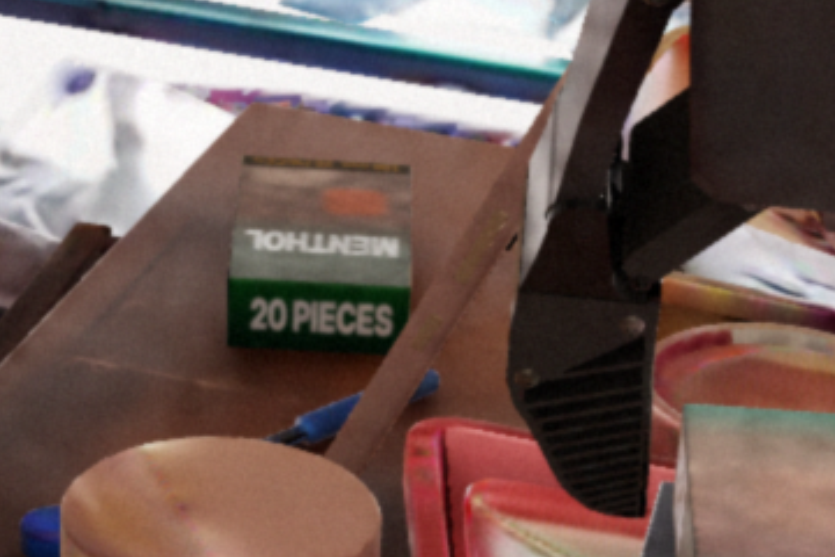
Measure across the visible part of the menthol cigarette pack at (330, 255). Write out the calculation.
True size ≈ 5.4 cm
Edge pixels: (230, 250), (410, 260)
Size in the image = sqrt((410 - 230)^2 + (260 - 250)^2) = 180 px
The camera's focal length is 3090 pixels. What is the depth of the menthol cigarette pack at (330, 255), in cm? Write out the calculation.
Distance = focal length * true size / size in the image = 3090 * 5.4 / 180 = 92.7 cm
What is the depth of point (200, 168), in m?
1.046
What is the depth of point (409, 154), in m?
1.074
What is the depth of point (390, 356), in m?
0.762
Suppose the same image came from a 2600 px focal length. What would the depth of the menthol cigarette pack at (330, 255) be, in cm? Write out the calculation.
Distance = focal length * true size / size in the image = 2600 * 5.4 / 180 = 78.0 cm
